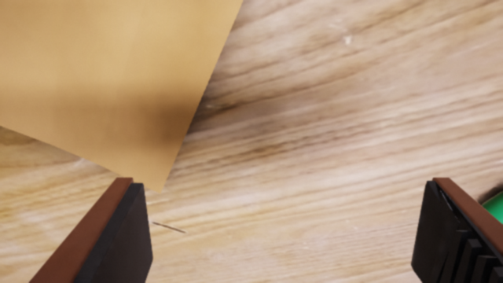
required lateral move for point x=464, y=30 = right
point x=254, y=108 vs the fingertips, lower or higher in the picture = higher
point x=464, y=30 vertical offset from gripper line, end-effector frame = 4.1 cm up
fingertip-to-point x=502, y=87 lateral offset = 10.4 cm to the right
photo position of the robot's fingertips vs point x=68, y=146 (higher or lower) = lower
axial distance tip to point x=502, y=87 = 8.0 cm
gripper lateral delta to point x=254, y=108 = 0.7 cm to the left
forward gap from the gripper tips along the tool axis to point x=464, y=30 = 7.5 cm
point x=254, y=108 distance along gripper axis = 8.9 cm
